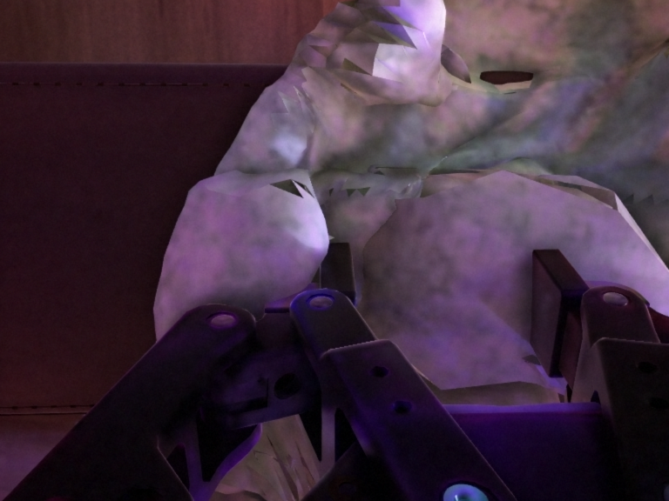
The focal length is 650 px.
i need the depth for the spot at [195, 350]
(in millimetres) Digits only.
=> 109
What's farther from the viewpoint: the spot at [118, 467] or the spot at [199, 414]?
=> spot at [199, 414]
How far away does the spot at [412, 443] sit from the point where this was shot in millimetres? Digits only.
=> 82
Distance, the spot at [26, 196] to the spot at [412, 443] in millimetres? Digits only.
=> 138
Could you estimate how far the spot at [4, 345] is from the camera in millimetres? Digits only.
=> 185
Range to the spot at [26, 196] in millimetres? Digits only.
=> 177
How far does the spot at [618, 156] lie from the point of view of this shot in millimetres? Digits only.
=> 178
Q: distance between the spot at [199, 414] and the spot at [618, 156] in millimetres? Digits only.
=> 129
